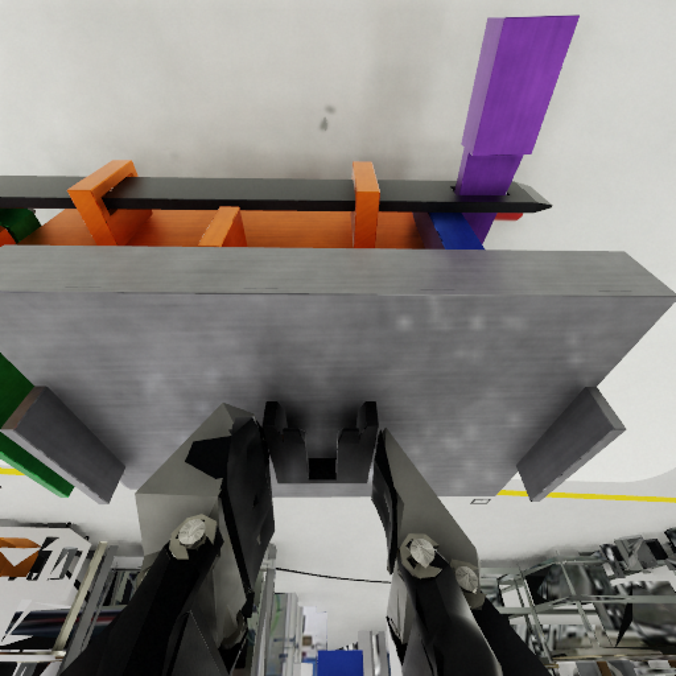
**Question:** Point the gripper at the purple bar: going by the camera picture, up or down?
**Answer:** Up

**Question:** Project the fingertip-to-purple bar vector onto the approach axis: how long is it?
**Answer:** 3.6 centimeters

**Question:** For alignment with the purple bar, would you move the gripper left or right?
**Answer:** Right

